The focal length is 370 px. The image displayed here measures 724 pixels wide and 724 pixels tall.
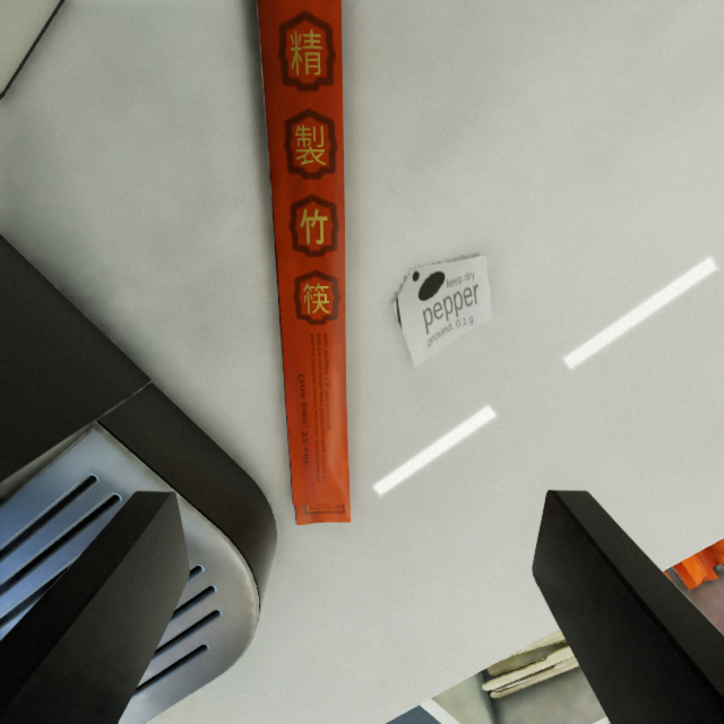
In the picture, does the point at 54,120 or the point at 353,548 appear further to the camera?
the point at 353,548

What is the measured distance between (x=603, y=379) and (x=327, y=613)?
0.191m

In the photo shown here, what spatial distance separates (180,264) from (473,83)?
0.426ft

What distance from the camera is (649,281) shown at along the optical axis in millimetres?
156

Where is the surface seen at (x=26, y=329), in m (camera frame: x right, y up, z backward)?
(-0.115, 0.011, -0.128)

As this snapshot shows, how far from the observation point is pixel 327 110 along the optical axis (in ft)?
0.413

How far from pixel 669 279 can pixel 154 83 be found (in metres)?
0.214

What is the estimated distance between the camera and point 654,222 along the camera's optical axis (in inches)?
5.85

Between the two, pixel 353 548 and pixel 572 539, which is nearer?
pixel 572 539

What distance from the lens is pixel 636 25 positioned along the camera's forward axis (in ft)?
0.422

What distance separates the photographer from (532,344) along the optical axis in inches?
6.43

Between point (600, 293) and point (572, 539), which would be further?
point (600, 293)

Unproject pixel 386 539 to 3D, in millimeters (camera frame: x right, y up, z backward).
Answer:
(13, -93, -195)

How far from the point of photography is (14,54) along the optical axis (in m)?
0.124

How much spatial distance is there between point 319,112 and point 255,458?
0.146 metres

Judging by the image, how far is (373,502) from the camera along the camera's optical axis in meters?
0.188

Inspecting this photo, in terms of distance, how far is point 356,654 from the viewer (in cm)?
22.1
